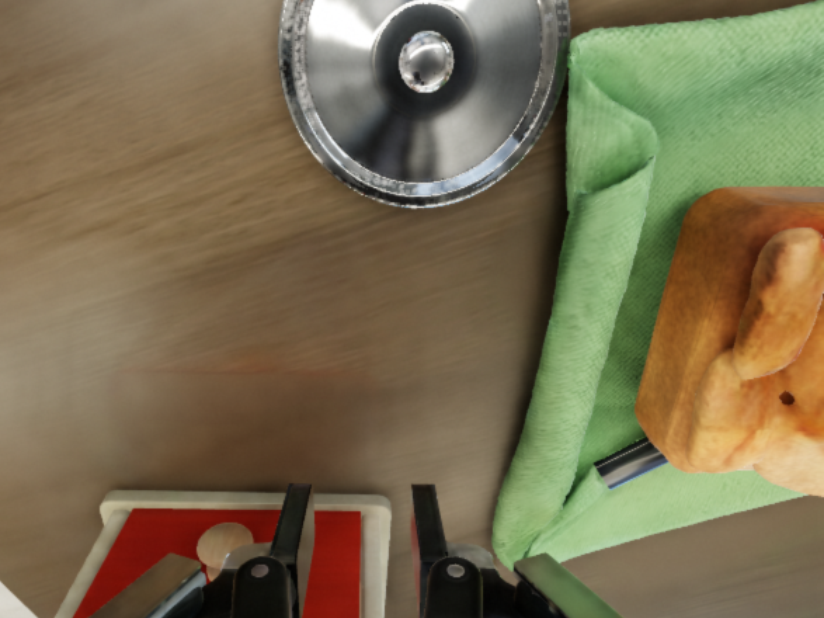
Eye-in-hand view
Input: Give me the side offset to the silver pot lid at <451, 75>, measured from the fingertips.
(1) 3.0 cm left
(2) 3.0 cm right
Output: (2) 3.0 cm right
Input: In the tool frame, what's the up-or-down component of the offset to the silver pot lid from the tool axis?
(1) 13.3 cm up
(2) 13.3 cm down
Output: (1) 13.3 cm up
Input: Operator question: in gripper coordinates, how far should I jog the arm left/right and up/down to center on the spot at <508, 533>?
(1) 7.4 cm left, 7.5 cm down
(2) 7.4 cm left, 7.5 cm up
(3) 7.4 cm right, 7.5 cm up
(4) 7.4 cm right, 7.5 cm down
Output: (4) 7.4 cm right, 7.5 cm down
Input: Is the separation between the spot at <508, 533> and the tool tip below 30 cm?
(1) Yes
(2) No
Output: (1) Yes
